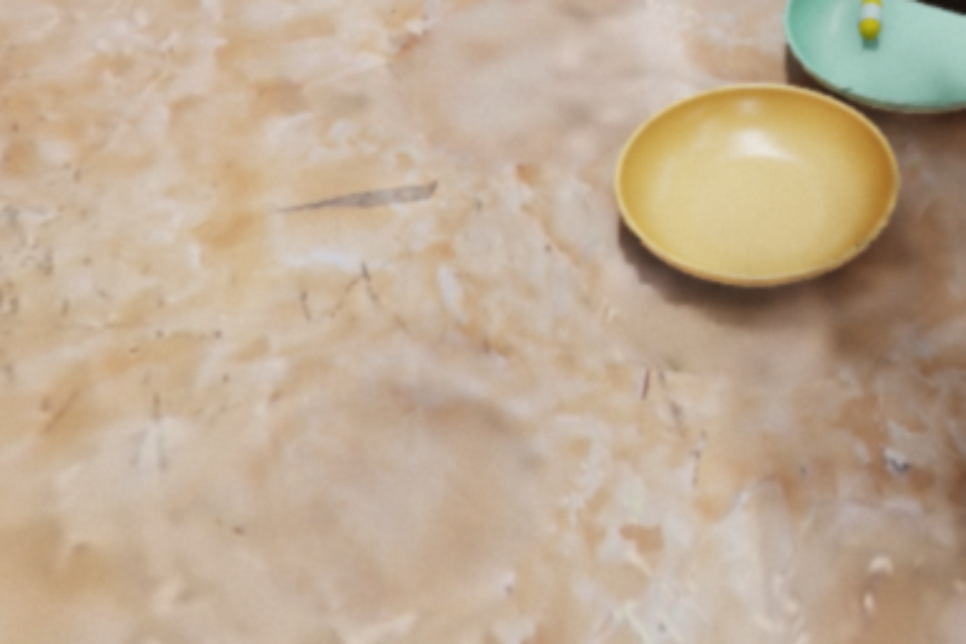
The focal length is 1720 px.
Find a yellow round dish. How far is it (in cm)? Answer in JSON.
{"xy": [813, 199], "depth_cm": 62.0}
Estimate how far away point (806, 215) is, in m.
0.615
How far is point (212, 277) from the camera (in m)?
0.651
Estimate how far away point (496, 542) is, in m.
0.546
